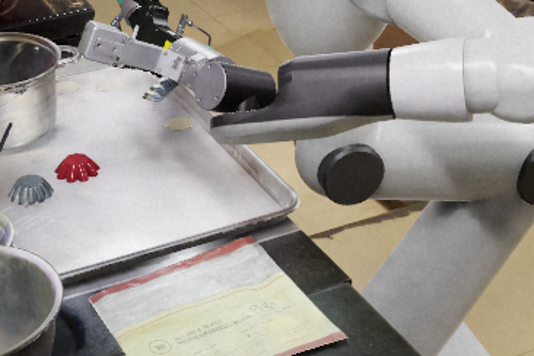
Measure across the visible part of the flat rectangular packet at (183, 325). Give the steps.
Actual span ~ 23.4 cm
Edge pixels: (121, 347), (297, 286)
Span in the image = sqrt((297 - 121)**2 + (347 - 286)**2) = 186 px
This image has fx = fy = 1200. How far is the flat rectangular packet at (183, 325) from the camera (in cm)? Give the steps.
Distance = focal length * actual span / span in the image = 1200 * 23.4 / 186 = 151.0 cm
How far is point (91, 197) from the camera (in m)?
1.709
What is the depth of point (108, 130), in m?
1.888
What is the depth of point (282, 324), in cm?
143.6
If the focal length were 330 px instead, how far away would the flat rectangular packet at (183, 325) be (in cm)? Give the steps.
Distance = focal length * actual span / span in the image = 330 * 23.4 / 186 = 41.5 cm
